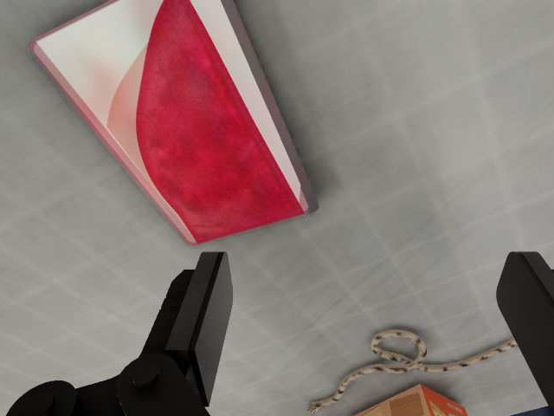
What distance is the beige rope at 453,366 from the robot's fingertips? [cm]
28.8 cm
What distance is pixel 83,384 from the robot's fingertips? [cm]
33.5 cm
What distance is pixel 10,82 from the robot's fingertips? [cm]
16.8 cm
What distance is pixel 473,4 from the robot's fingertips? [cm]
11.7 cm
